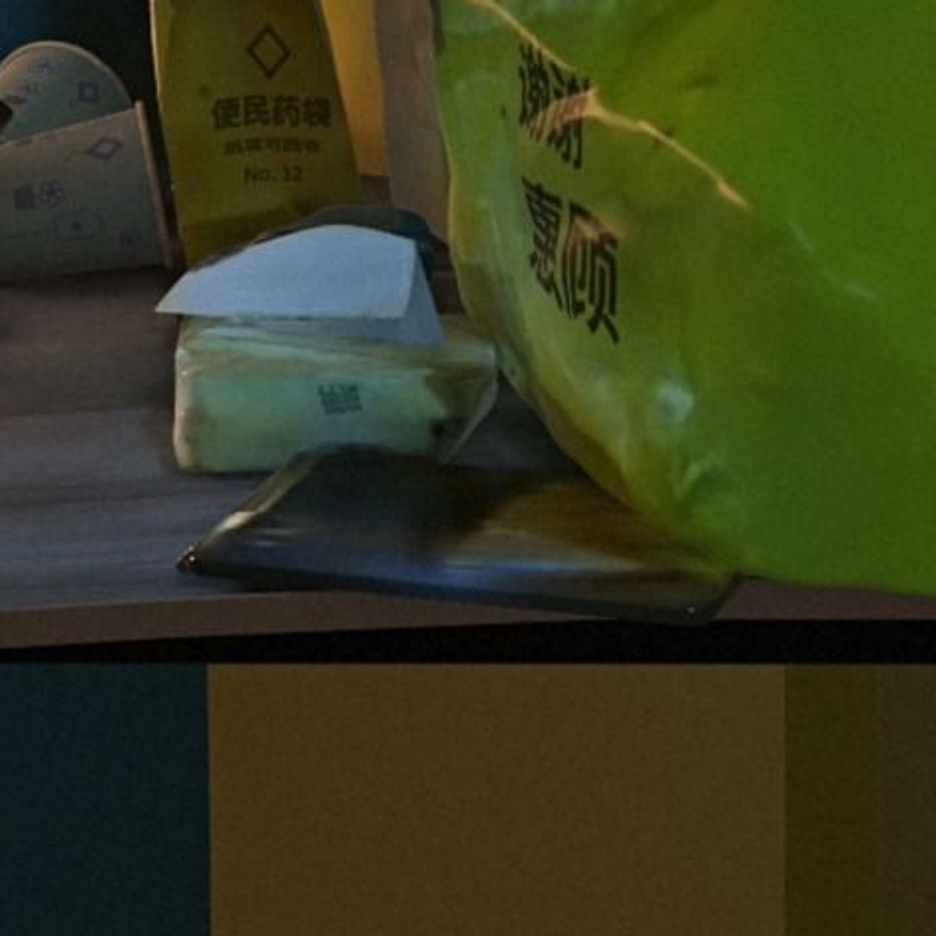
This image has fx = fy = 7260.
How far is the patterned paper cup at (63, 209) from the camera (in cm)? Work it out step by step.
Real size ≈ 6.1 cm
Edges: (48, 131), (75, 272)
Size in the image = √((75 - 48)² + (272 - 131)²) = 144 px
Distance = focal length · real size / size in the image = 7260 · 6.1 / 144 = 307.5 cm
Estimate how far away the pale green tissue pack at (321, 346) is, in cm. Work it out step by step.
Real size ≈ 12.4 cm
Edges: (175, 353), (489, 339)
Size in the image = √((489 - 175)² + (353 - 339)²) = 314 px
Distance = focal length · real size / size in the image = 7260 · 12.4 / 314 = 286.7 cm
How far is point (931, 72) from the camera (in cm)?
267.7
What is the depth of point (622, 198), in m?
2.707
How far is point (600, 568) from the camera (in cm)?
268.2
